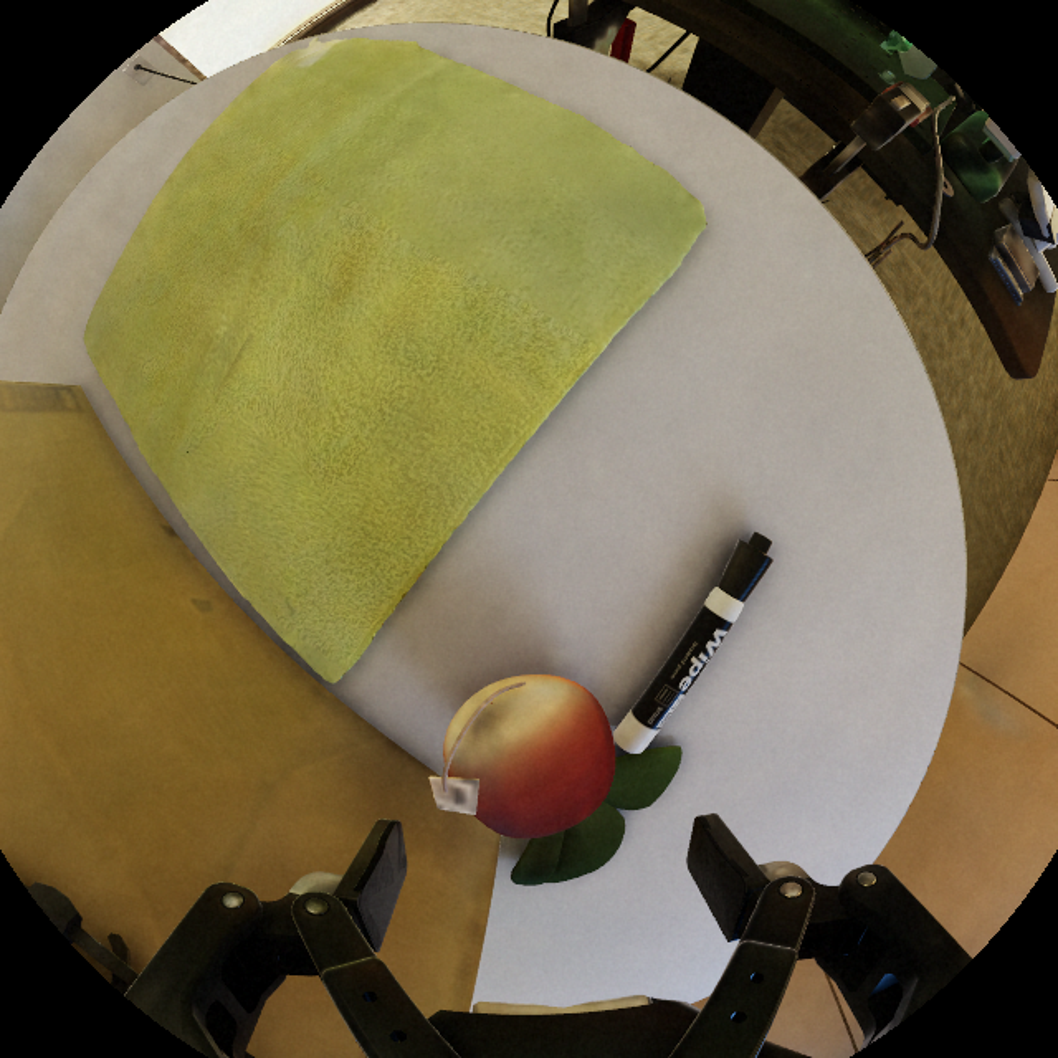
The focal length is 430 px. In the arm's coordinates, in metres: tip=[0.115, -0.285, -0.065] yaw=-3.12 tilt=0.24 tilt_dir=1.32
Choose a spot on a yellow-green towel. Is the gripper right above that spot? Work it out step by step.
Yellow-green towel: pixel (410, 187)
Spot straight below the gripper: (550, 767)
Offset right in the image: about -0.071 m
Offset up in the image: about 0.255 m
Image right, in the arm's axes = (cos(yaw), sin(yaw)) = (cos(-3.12), sin(-3.12)) = (-1.000, -0.022)
Image up, in the arm's axes = (-sin(yaw), cos(yaw)) = (0.022, -1.000)
Move = offset right * image right + offset up * image up = -0.071 * (-1.000, -0.022) + 0.255 * (0.022, -1.000) = (0.077, -0.253) m
Target = tip + move = (0.115, -0.285) + (0.077, -0.253) = (0.192, -0.538) m
Length of the move = sqrt(0.077^2 + (-0.253)^2) = 0.264 m
Lined up (within 0.02 m)? 0.264 >= 0.02, so no
